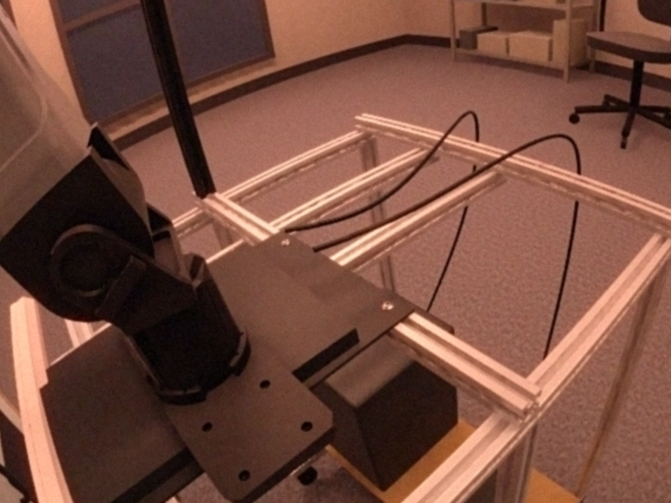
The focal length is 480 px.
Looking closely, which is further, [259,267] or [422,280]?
[422,280]

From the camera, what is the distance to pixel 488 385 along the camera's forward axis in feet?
0.828

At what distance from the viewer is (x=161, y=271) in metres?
0.202

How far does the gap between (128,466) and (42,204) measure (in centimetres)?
15.3

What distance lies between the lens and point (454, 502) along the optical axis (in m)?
0.223

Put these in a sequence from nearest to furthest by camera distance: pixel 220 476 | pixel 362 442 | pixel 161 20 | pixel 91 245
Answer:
1. pixel 91 245
2. pixel 220 476
3. pixel 161 20
4. pixel 362 442

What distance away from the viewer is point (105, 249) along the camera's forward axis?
18.6 cm

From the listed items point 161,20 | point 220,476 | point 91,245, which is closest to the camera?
point 91,245

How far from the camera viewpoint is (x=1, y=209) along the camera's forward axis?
0.540 feet

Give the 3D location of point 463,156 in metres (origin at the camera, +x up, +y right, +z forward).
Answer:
(0.113, 0.146, 0.535)

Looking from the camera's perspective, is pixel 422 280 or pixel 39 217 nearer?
pixel 39 217

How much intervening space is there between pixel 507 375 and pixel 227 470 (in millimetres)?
164

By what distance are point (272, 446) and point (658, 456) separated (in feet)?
2.982

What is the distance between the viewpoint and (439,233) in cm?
153.3

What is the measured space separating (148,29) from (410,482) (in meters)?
0.783

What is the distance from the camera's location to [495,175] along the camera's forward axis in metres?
0.504

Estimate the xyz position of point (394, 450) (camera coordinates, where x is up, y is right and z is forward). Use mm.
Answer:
(-322, 88, 718)

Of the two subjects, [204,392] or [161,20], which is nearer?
[204,392]

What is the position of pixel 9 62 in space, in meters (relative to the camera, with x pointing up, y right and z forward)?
(0.077, -0.132, 0.151)

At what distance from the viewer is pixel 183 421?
243 mm

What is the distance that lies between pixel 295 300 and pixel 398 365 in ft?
1.230

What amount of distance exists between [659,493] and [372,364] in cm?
63.4

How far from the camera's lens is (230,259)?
38.5 centimetres
